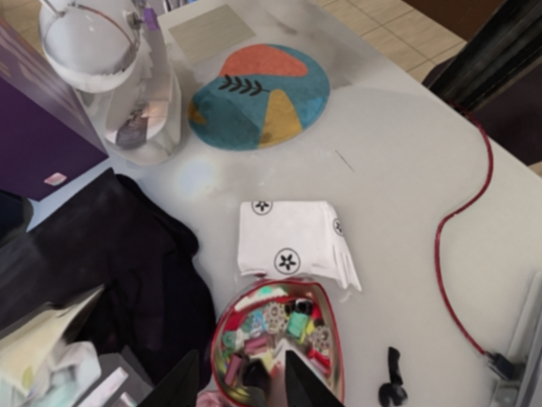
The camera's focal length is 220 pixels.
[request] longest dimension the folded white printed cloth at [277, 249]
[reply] 5 in.
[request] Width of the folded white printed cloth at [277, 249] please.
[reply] Just about 3 in.
